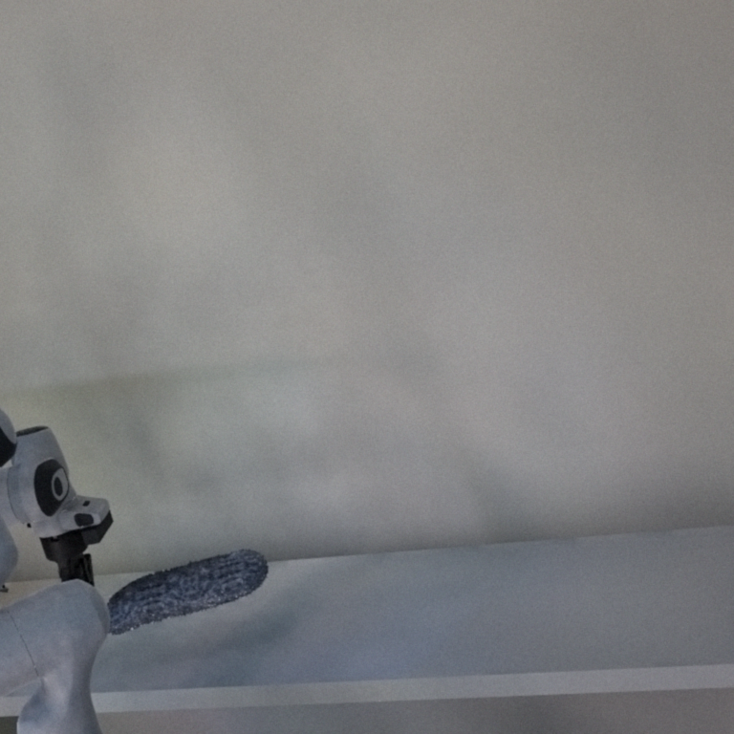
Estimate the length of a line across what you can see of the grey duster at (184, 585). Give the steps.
Real span ~ 8.0 cm
Edges: (179, 566), (192, 613)
Span in pixels = sqrt((192 - 179)**2 + (613 - 566)**2) = 49 px
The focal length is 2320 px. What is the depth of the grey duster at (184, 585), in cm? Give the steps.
Depth = focal length * real span / span in pixels = 2320 * 8.0 / 49 = 378.8 cm
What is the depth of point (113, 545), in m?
4.252
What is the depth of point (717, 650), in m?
3.315
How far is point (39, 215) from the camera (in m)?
3.965
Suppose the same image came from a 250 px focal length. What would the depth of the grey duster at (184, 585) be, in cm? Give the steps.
Depth = focal length * real span / span in pixels = 250 * 8.0 / 49 = 40.8 cm
